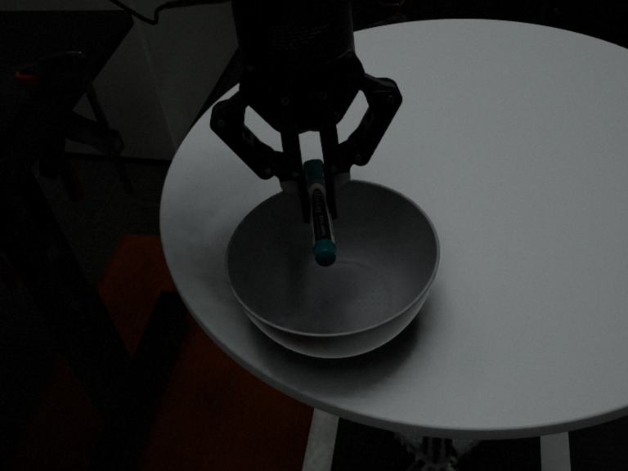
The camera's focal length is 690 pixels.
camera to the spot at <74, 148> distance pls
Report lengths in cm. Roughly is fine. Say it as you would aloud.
One hundred ninety-eight centimetres.
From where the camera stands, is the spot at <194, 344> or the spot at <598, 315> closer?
The spot at <598, 315>.
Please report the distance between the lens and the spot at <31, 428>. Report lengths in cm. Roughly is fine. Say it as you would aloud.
One hundred thirty-nine centimetres.
